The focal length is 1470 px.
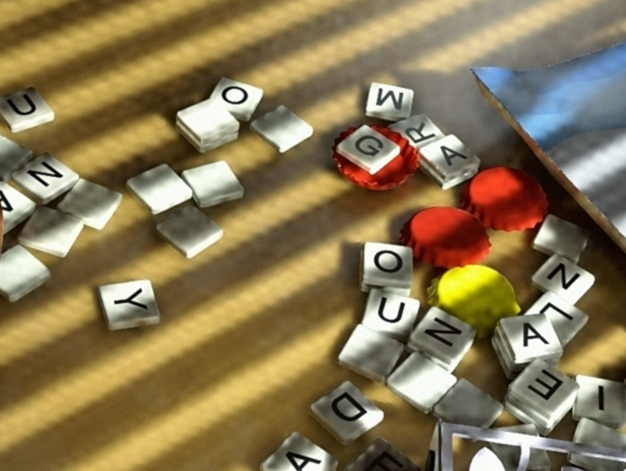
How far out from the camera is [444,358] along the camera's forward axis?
514 mm

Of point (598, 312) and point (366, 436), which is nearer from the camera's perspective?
point (366, 436)

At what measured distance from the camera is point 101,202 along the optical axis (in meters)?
0.548

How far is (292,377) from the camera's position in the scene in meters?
0.508

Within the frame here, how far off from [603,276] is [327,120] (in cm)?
13.0

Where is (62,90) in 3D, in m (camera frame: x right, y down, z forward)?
(-0.102, -0.059, 0.595)

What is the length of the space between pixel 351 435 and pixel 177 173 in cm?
13.8

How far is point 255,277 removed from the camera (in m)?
0.538

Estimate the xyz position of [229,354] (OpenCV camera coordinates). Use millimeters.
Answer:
(-29, 41, 512)

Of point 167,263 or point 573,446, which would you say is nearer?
point 573,446

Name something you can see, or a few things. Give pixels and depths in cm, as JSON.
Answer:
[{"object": "letter tile", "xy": [345, 412], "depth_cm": 49.5}]

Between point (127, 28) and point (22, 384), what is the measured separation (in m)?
0.196

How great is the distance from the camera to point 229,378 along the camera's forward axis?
0.504 meters

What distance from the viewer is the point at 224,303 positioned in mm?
528

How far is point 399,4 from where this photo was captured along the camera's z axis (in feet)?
2.187

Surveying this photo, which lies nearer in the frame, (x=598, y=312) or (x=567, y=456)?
(x=567, y=456)

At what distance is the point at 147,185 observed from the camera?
0.557m

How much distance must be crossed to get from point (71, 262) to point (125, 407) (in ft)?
0.222
